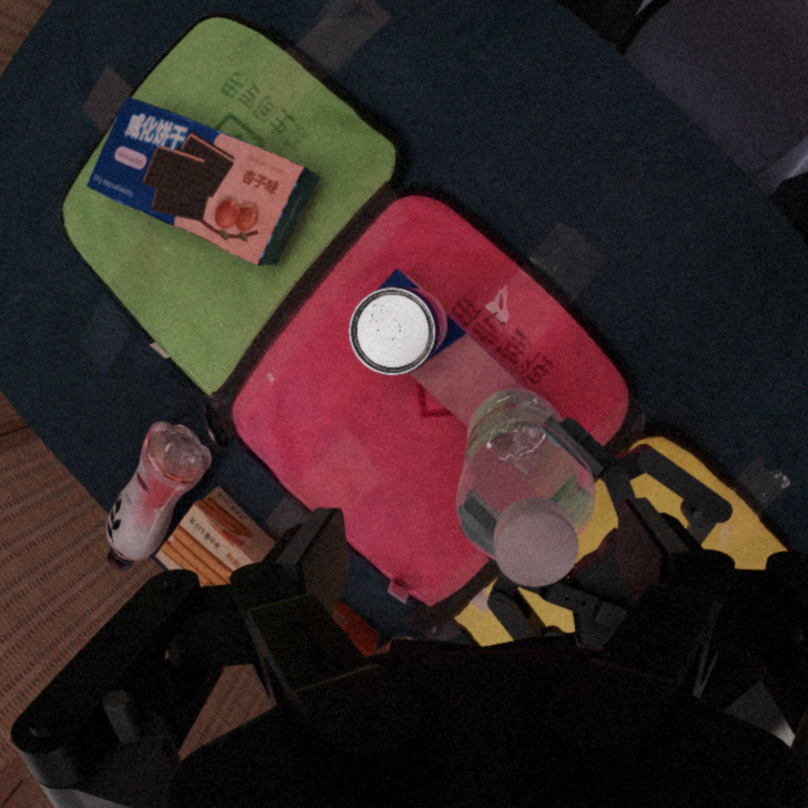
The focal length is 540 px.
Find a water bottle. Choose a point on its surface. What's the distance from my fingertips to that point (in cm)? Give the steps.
Where the fingertips would meet: pixel (481, 532), depth ≈ 14.9 cm
Water bottle: pixel (490, 476), depth ≈ 23.4 cm
Forward = object depth − fingertip depth = 23.4 − 14.9 = 8.5 cm
Right of the fingertips ≈ 0.6 cm
Down from the fingertips ≈ -0.1 cm
Distance = √(forward² + right² + down²) = √(8.5² + 0.6² + (-0.1)²) = 8.5 cm
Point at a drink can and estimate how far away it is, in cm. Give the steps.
Location: (395, 316)
Edges: (397, 286), (397, 374)
Apparent size = 374 − 286 = 88 px
True size ≈ 5.2 cm
Depth = focal length × true size ÷ apparent size = 540 × 5.2 ÷ 88 = 31.9 cm
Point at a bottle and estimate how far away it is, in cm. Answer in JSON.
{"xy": [131, 516], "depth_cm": 43.3}
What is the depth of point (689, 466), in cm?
47.5
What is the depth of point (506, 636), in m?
0.506
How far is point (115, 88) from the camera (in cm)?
42.5
